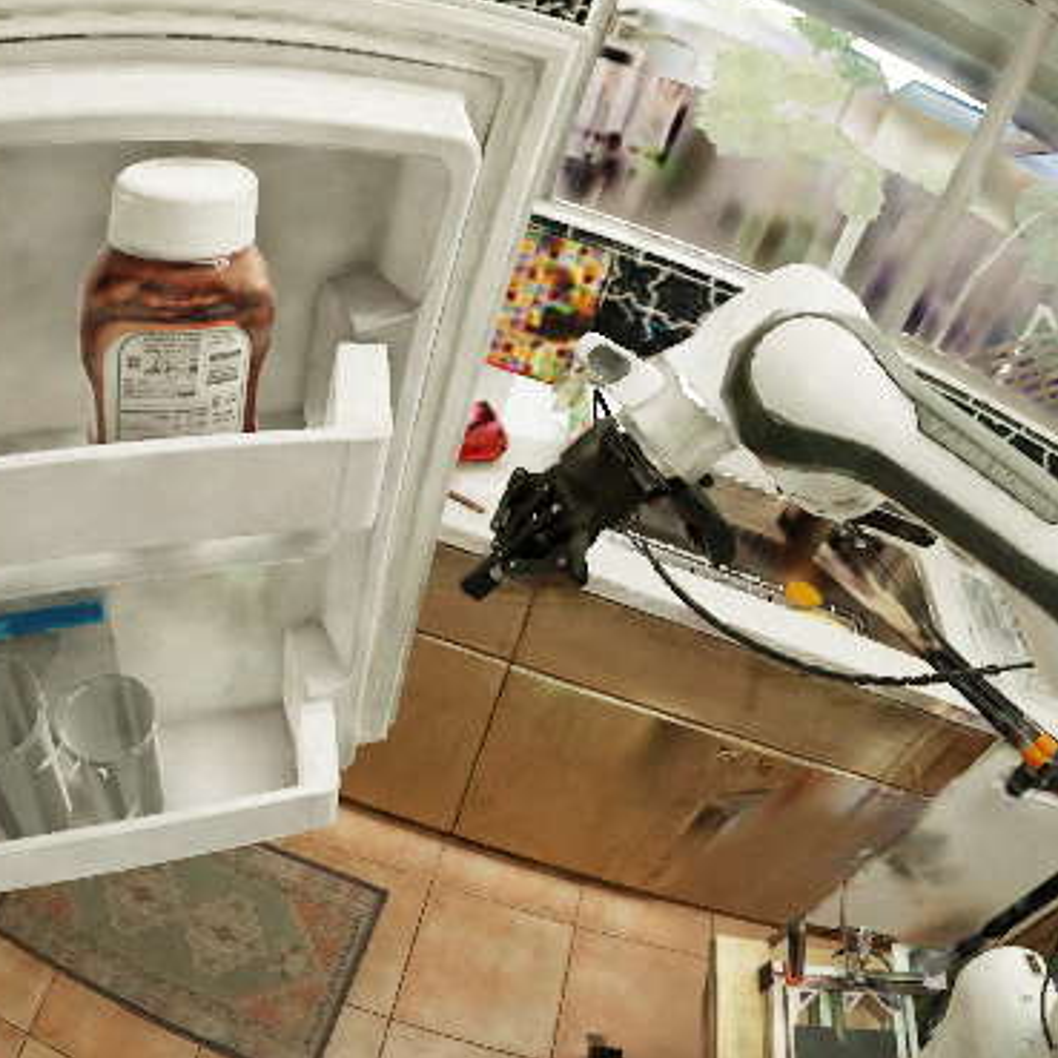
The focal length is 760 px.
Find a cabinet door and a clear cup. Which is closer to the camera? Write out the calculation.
Cabinet door: at (640, 784), depth ≈ 148.4 cm
Clear cup: at (90, 712), depth ≈ 39.7 cm
Comparison: 39.7 < 148.4
Closer: clear cup
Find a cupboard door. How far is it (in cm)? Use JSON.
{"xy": [784, 807], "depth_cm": 147.8}
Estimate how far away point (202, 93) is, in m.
0.20
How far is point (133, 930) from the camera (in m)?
1.32
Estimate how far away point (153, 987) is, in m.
1.25
